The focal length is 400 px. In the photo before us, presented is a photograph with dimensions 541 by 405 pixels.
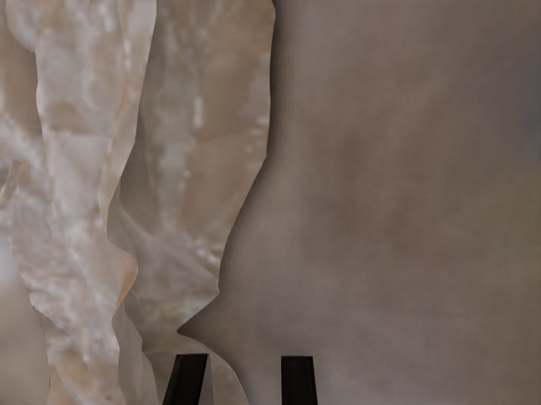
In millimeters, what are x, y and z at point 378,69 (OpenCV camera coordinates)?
(22, -26, 79)

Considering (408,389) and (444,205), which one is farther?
(408,389)

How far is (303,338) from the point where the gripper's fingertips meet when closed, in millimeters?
26

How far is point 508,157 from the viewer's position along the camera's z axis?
75mm

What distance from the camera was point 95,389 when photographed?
0.486 feet

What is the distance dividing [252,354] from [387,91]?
0.299 feet

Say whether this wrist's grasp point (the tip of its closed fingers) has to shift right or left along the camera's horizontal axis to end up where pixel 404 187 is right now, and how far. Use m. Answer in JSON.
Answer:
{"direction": "right", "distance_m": 0.035}

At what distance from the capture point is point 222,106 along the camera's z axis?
0.08 meters

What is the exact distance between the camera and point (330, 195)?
0.310ft

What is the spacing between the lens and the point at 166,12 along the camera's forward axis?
0.245 feet

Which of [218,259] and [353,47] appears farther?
[218,259]

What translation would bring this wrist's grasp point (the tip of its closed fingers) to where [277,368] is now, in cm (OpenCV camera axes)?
(0.8, 0.9, 3.1)

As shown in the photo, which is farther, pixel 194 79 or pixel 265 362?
pixel 265 362

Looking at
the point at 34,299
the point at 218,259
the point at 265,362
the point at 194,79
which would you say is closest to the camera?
the point at 194,79

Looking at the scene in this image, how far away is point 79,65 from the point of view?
0.09m

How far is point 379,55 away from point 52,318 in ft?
0.49

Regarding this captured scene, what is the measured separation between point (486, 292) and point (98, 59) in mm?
97

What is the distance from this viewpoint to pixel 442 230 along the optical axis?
86mm

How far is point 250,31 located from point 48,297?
0.422 feet

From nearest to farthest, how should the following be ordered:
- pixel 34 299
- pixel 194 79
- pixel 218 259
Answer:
pixel 194 79 → pixel 218 259 → pixel 34 299

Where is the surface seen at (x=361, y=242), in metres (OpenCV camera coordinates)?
(0.022, 0.010, 0.096)

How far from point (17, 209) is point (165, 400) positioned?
0.08 metres

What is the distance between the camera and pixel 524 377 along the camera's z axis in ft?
0.30

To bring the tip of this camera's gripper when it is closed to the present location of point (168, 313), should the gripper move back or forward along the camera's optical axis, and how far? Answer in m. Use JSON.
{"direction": "forward", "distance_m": 0.022}

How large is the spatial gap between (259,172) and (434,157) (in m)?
0.04

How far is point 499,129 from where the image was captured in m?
0.07

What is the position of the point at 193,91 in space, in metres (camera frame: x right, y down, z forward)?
(-0.015, -0.022, 0.079)
